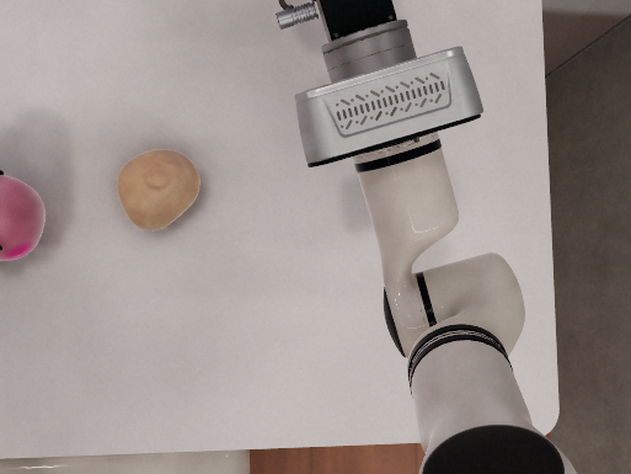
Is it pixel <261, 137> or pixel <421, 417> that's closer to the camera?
Pixel <421, 417>.
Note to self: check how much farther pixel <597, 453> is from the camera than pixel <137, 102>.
64.9 cm.
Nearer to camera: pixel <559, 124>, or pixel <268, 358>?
Pixel <268, 358>.
